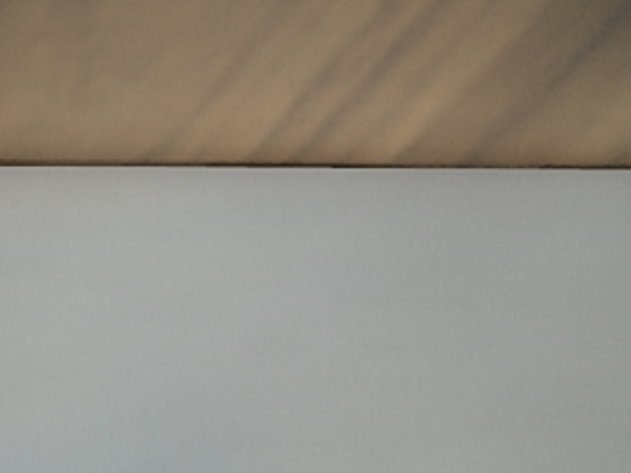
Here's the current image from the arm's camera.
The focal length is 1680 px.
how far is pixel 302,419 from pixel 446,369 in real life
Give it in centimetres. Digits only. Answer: 1.6
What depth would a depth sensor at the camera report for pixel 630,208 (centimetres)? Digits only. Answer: 18.9
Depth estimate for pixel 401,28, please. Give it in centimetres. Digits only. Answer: 17.8
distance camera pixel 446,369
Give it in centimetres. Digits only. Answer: 17.2
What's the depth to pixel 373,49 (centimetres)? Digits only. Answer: 18.0
